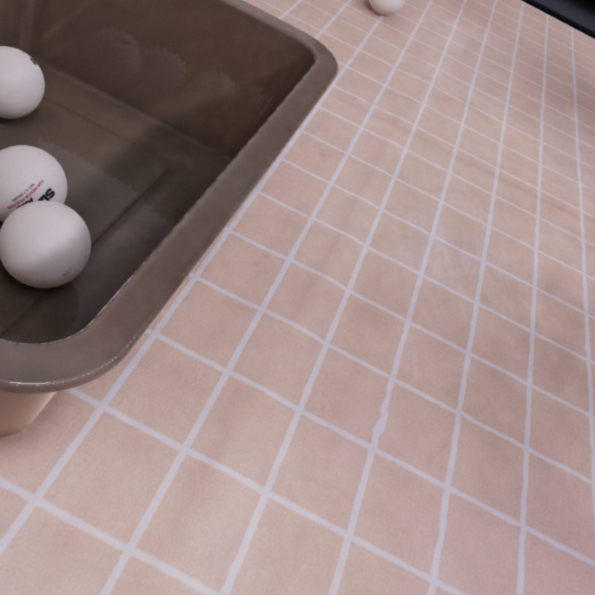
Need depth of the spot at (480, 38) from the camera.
80.3 centimeters.
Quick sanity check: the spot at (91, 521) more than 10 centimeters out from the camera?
yes
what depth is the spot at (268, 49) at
It's roughly 40.8 centimeters from the lens.
